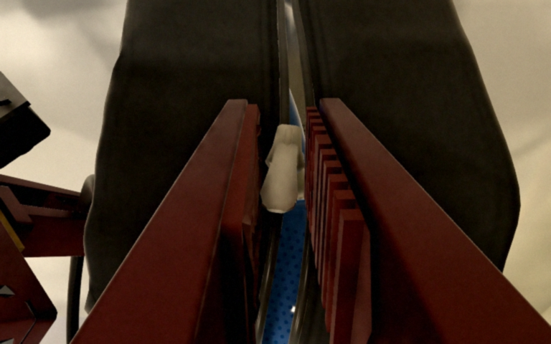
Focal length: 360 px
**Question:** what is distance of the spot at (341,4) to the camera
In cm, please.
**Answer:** About 10.4 cm.

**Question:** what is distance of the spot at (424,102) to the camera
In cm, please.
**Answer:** About 8.5 cm.

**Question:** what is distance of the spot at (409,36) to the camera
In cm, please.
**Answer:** About 9.4 cm.

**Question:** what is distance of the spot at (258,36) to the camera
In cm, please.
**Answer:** About 10.2 cm.

